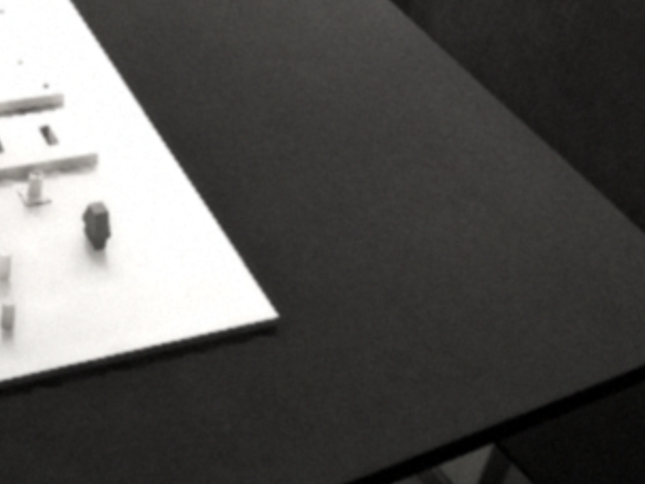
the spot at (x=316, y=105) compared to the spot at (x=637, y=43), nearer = spot at (x=316, y=105)
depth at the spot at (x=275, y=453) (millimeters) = 800
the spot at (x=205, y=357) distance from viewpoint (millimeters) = 843
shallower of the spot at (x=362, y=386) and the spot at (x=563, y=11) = spot at (x=362, y=386)
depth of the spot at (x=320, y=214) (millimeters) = 960
